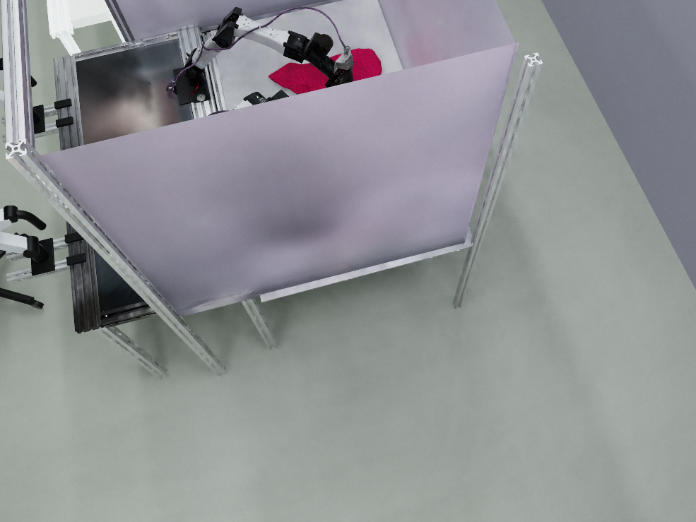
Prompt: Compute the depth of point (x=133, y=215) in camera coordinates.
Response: around 5.2 ft

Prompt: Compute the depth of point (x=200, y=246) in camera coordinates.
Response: around 5.9 ft

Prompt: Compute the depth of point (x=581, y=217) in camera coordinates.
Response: around 10.1 ft

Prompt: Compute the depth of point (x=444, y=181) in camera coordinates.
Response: around 6.0 ft

